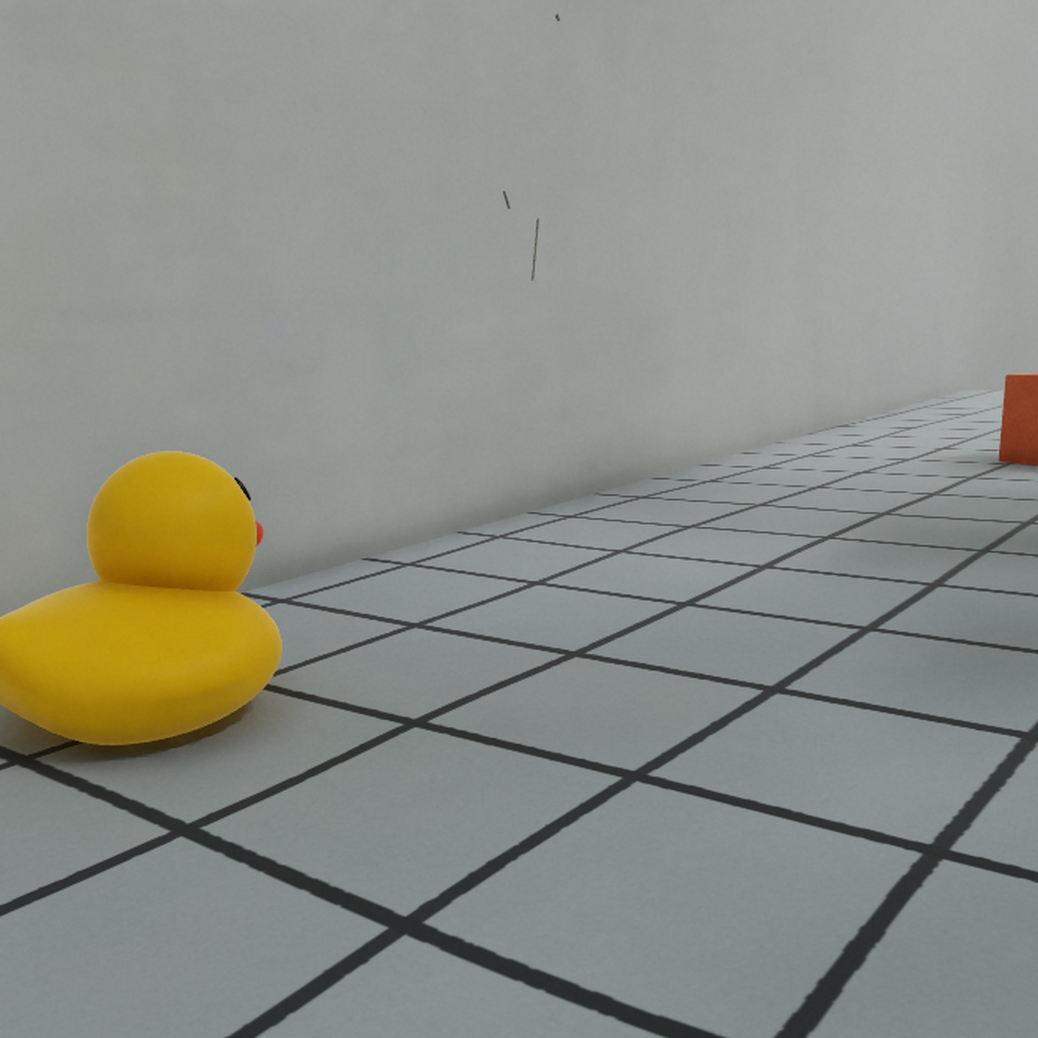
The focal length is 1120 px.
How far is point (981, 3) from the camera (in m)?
0.808
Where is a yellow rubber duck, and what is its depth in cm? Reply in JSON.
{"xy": [51, 669], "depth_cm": 16.2}
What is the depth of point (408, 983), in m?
0.108
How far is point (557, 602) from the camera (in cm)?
25.4
